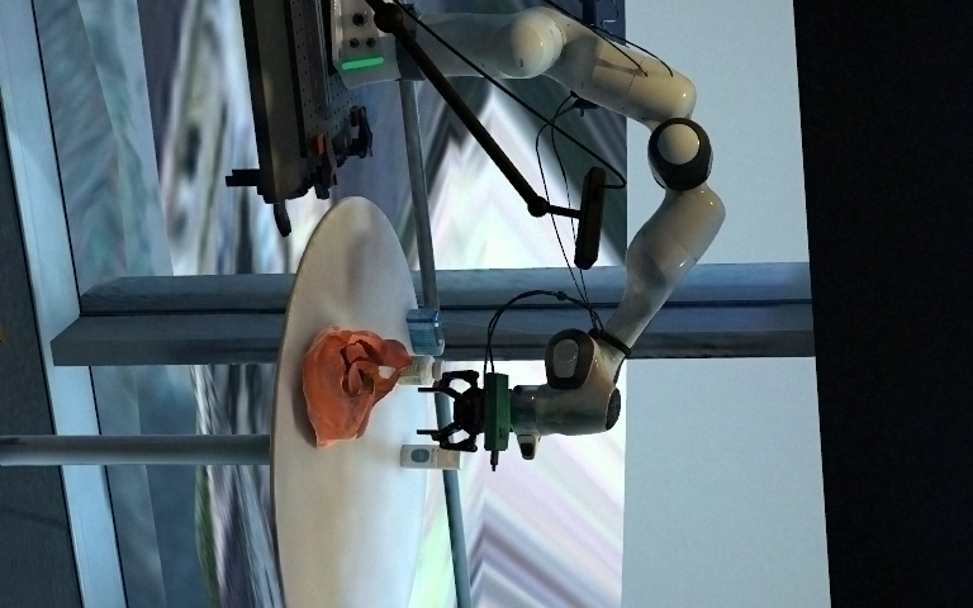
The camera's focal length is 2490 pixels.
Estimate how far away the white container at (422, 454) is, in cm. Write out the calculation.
Actual size ≈ 7.1 cm
Edge pixels: (400, 455), (436, 457)
Apparent size = √((436 − 400)² + (457 − 455)²) = 36 px
Depth = focal length × actual size ÷ apparent size = 2490 × 7.1 ÷ 36 = 491.1 cm
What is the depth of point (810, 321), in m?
5.306
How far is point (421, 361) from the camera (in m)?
4.664
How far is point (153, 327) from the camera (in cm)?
572.3
